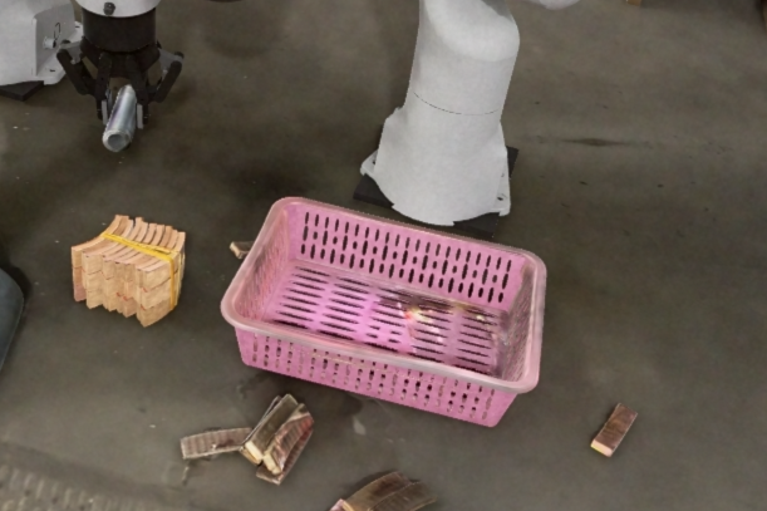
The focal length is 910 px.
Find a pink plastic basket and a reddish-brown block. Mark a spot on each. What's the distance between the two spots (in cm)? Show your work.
Pink plastic basket: pixel (289, 225), depth ~ 94.9 cm
Reddish-brown block: pixel (600, 442), depth ~ 81.6 cm
Gap across the image ~ 35.0 cm
Depth gap = 94.9 - 81.6 = 13.3 cm
Straight-line distance = sqrt(gap across the image**2 + depth gap**2) = sqrt(35.0**2 + 13.3**2) = 37.4 cm
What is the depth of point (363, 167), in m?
1.113
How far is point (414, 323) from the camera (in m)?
0.914
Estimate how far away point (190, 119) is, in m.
1.163
